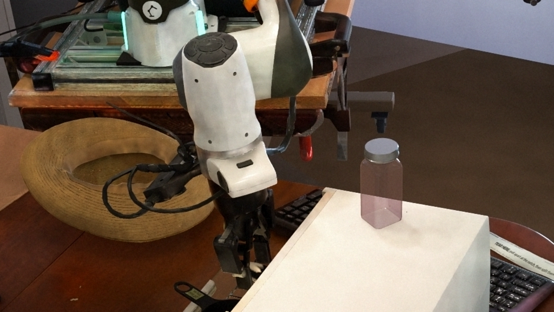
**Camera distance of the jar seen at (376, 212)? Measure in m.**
1.46 metres.

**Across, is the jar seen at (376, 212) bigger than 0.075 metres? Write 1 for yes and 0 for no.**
0

